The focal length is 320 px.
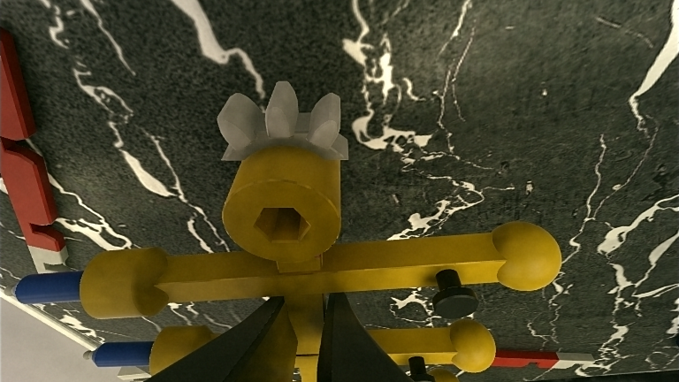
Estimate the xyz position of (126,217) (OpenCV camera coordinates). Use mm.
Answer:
(-107, 13, 159)

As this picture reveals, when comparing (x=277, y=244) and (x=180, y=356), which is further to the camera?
(x=180, y=356)

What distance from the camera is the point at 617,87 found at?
0.362 feet

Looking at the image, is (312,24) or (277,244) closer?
(277,244)

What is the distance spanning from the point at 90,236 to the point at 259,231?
0.161m

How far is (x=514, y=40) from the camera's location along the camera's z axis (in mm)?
102

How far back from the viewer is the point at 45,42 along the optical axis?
10.6cm

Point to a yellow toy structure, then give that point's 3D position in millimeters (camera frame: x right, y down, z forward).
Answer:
(262, 217), at (-15, 5, 62)

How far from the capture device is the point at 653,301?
0.195 m

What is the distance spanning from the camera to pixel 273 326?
0.261 ft

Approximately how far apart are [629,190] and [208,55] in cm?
18.2

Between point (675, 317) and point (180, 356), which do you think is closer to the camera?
point (180, 356)

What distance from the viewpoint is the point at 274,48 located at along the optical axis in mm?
105

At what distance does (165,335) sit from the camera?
0.123 m

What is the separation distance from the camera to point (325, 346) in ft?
0.219

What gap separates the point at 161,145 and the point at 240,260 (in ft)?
0.235

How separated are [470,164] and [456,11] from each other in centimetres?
6.0

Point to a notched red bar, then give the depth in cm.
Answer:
[514,357], 23.6 cm

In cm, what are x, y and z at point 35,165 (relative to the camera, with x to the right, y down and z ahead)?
(-12.7, -1.1, 13.2)
